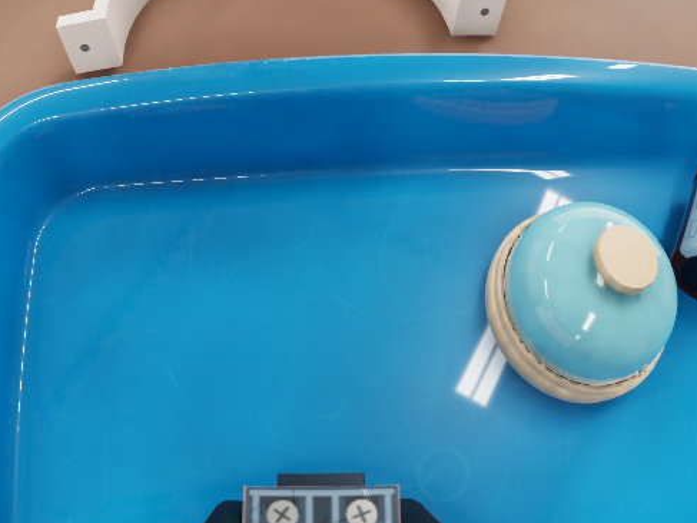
how far away is the white semicircular bracket at (99, 35) from the camera in this shot
I need it in millimetres. Number only. 206
the depth at the surface at (581, 297) (millimetres)? Number only. 150
Is the surface at (351, 324) or the surface at (561, 7) the nearer one? surface at (351, 324)
Tell me the distance from the viewpoint to the surface at (513, 472). I need it in millimetres. Number only. 158
What's the depth of the surface at (222, 437) in this frame (millimetres)? Number only. 157
Depth reading at the surface at (275, 483) (millimetres)? Number only. 152
Let me know the depth of the surface at (218, 378). I need it in millimetres. Number only. 165
